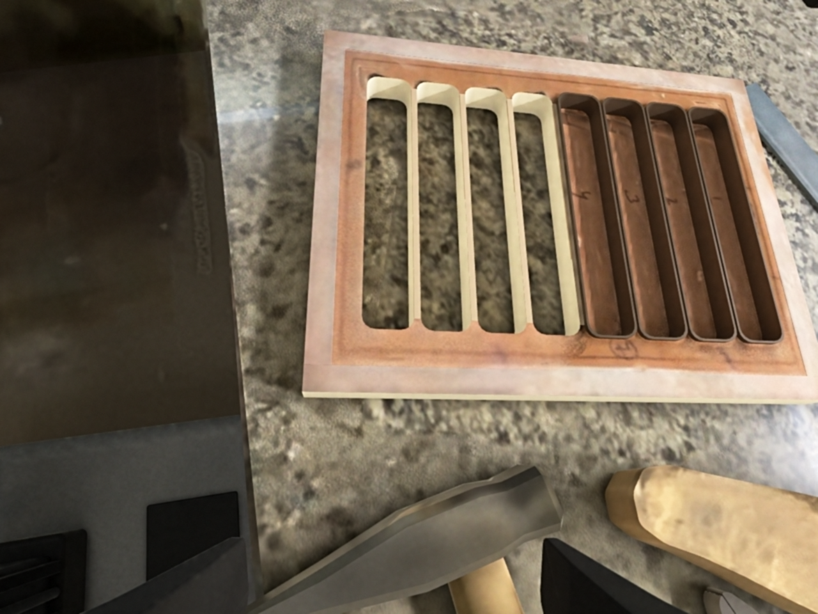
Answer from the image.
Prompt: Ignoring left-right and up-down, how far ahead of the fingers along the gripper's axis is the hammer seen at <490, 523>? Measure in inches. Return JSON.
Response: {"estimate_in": 2.7}

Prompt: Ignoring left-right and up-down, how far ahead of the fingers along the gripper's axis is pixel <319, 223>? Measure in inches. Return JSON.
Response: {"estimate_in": 4.9}

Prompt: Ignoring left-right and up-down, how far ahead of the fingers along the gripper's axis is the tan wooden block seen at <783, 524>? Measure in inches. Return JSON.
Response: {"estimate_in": 3.2}

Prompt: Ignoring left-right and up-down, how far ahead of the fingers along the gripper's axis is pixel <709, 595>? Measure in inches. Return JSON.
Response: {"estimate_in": 3.2}

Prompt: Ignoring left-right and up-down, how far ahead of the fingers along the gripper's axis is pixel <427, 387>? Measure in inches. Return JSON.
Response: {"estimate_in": 3.8}

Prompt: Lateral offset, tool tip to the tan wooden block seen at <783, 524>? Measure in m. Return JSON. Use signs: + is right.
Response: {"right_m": 0.146}

